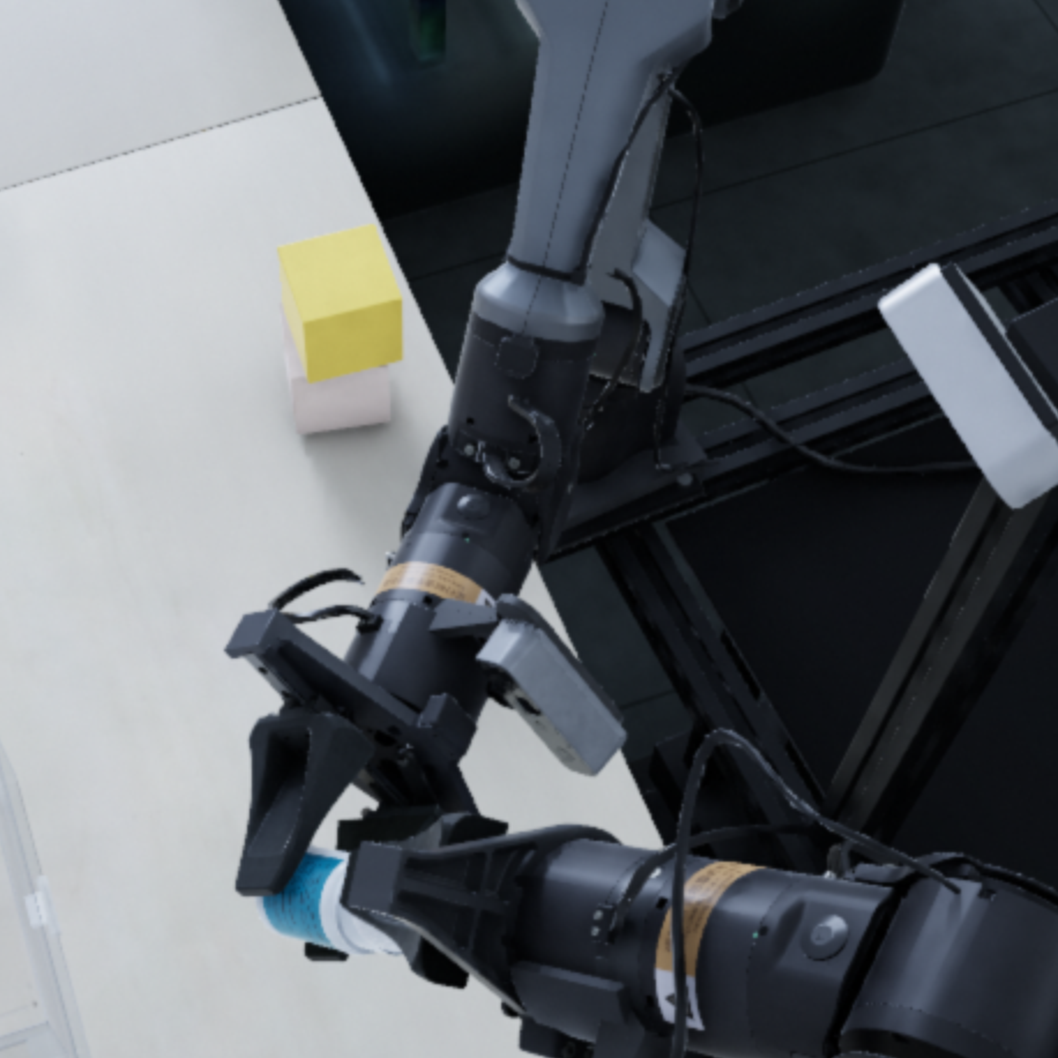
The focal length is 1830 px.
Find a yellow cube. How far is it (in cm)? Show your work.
Pixel: (352, 329)
Edges: (325, 234), (359, 371)
Apparent size = sqrt((359 - 325)**2 + (371 - 234)**2) = 141 px
True size ~ 8.3 cm
Depth = focal length * true size / apparent size = 1830 * 8.3 / 141 = 107.7 cm
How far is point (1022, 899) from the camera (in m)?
0.465
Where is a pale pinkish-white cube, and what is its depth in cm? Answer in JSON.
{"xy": [340, 405], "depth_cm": 113.7}
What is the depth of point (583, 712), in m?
0.719
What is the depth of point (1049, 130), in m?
2.235
